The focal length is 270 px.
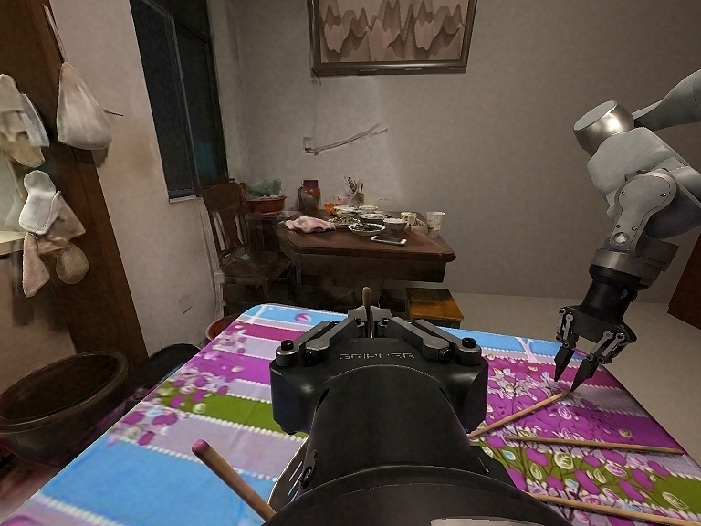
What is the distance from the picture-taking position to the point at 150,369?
1266 millimetres

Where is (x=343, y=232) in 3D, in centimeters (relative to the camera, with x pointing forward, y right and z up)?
(148.3, -3.7, 16.5)

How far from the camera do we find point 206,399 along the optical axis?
0.434 m

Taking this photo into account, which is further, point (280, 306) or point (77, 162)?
point (77, 162)

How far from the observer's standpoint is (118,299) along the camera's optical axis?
1.150 meters

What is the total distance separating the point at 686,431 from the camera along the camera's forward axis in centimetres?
118.8

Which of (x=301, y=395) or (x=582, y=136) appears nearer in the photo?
(x=301, y=395)

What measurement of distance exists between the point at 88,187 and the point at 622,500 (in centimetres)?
156.1

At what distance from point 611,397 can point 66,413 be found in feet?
4.876

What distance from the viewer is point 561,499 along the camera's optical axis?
12.27 inches

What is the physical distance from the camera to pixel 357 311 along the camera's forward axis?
191mm

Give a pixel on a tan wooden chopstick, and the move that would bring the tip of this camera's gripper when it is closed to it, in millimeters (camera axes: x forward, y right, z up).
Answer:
(576, 503), offset (75, 240, -233)

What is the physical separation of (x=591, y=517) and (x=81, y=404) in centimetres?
136.9

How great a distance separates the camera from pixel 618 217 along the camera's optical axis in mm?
376

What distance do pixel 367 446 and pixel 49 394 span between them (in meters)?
1.717

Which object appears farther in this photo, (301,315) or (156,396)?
(301,315)

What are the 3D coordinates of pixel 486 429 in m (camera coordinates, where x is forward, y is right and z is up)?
(0.394, 0.194, -0.239)

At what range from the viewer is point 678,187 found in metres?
0.338
